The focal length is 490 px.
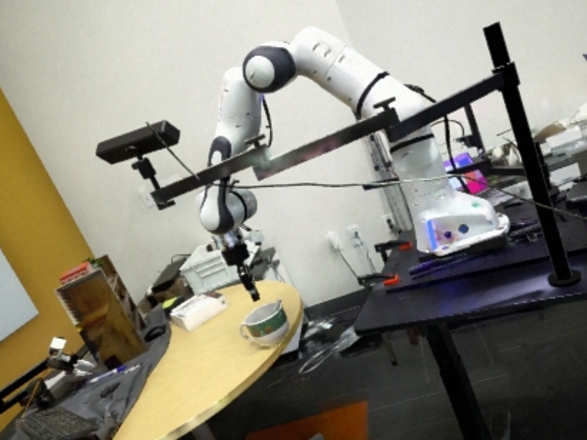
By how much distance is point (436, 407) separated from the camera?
6.460 feet

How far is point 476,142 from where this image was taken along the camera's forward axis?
264.3 centimetres

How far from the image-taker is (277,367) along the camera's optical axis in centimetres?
285.2

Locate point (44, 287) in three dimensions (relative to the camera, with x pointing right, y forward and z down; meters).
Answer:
(-1.428, 2.848, 0.392)

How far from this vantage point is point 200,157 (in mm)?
3066

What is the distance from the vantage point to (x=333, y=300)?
10.487 ft

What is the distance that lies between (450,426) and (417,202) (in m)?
1.098

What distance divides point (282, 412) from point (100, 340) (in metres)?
1.049

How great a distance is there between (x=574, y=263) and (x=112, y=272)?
1669 mm

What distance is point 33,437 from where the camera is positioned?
4.244ft

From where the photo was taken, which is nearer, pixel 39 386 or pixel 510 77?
pixel 510 77

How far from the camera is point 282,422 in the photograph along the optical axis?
91.38 inches

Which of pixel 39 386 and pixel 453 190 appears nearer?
pixel 453 190

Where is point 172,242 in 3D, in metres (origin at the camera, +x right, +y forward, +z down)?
(-0.796, 3.251, 0.147)

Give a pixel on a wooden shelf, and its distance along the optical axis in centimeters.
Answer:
(103,335), 173.7 centimeters

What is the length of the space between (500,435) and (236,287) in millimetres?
1127

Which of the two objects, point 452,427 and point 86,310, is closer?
point 86,310

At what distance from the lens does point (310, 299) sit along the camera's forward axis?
3221 mm
